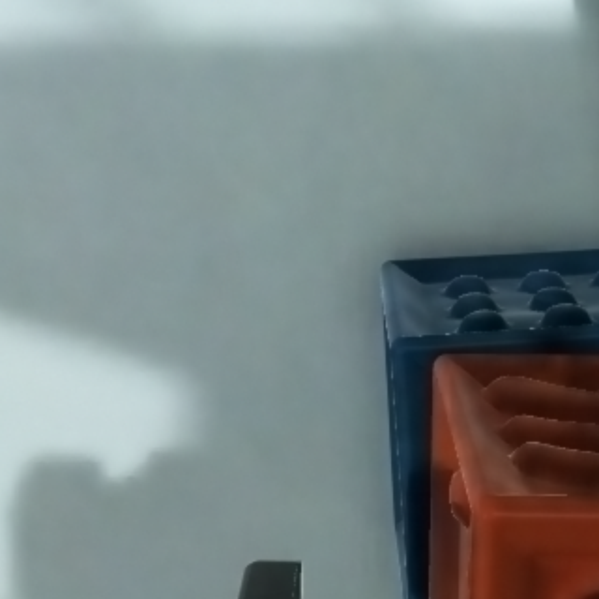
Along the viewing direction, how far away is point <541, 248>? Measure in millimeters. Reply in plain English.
Along the camera's viewing axis, point <541, 248> is 229 millimeters out.
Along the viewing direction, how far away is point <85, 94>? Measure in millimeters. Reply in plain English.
Along the camera's viewing axis, point <85, 94> is 226 millimeters out.
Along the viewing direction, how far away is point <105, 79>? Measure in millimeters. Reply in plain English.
Along the camera's viewing axis, point <105, 79> is 226 millimeters out.
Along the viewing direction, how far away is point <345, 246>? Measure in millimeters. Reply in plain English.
Along the camera's viewing axis, point <345, 246> is 231 millimeters out.
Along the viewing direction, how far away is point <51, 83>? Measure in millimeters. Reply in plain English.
Along the camera's viewing axis, point <51, 83> is 226 millimeters out.
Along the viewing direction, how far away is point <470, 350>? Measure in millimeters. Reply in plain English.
Along the camera's viewing axis, point <470, 350> is 177 millimeters out.
